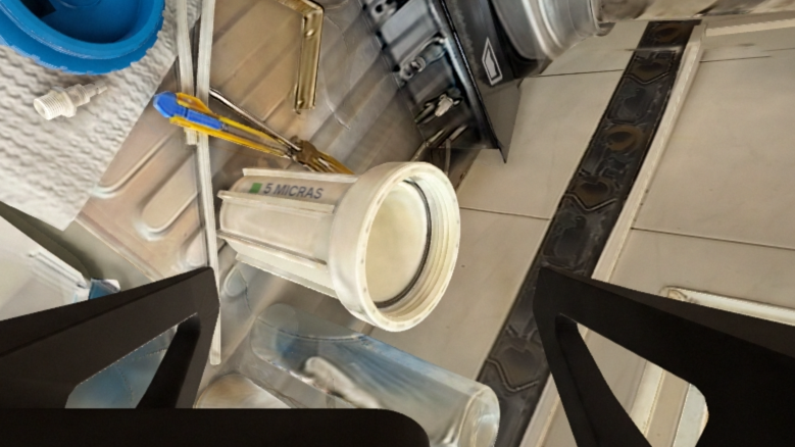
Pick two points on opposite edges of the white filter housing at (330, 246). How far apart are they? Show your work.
Physical size ≈ 18.9 cm
Opposite edges: (232, 246), (458, 246)
Size in the image = 458 − 232 = 226 px
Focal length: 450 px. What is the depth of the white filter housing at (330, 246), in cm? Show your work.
Distance = focal length × physical size / size in the image = 450 × 18.9 / 226 = 37.6 cm
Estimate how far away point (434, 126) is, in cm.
55.6
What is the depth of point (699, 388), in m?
0.068
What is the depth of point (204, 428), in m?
0.044
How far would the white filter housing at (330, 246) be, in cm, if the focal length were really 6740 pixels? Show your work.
Distance = focal length × physical size / size in the image = 6740 × 18.9 / 226 = 563.7 cm
